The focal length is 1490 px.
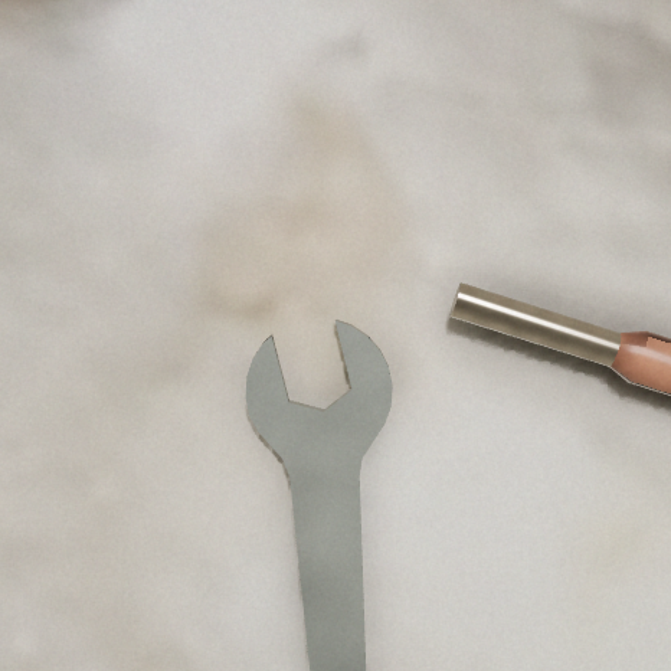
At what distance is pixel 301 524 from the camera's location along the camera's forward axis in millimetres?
256

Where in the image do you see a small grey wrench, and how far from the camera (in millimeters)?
(330, 549), 256 millimeters

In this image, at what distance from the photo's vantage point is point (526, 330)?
245 mm

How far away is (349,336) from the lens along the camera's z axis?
25.1 cm

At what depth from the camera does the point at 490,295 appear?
246mm

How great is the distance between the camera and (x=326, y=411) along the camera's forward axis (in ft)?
0.83

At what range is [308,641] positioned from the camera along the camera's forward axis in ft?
0.85

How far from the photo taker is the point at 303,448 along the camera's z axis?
254 mm
